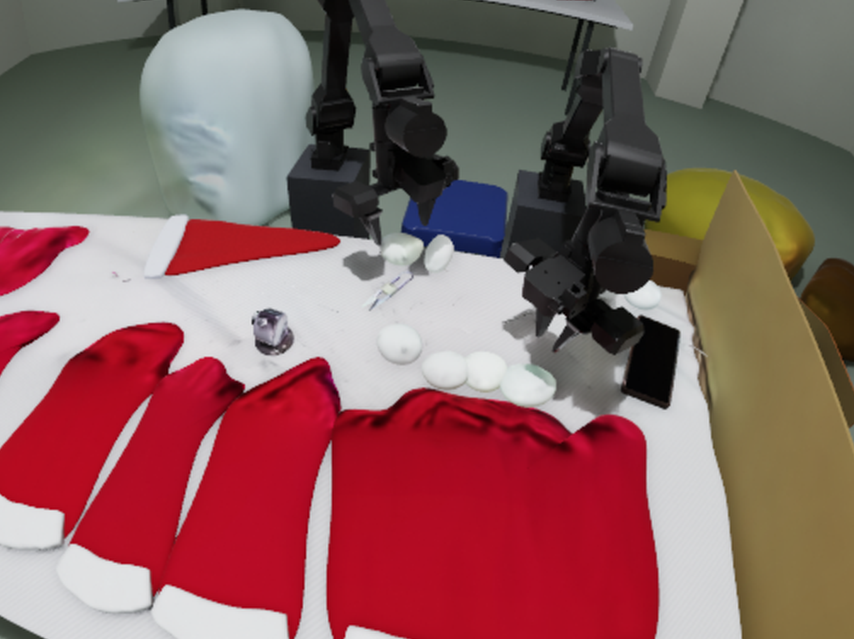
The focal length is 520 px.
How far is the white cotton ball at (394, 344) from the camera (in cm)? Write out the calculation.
Physical size ≈ 5.9 cm
Opposite edges: (376, 344), (421, 344)
Size in pixels = 421 - 376 = 45 px
Distance from the camera = focal length × physical size / size in pixels = 520 × 5.9 / 45 = 68.2 cm
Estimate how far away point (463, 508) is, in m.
0.538
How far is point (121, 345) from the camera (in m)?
0.613
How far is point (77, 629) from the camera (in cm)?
38.9
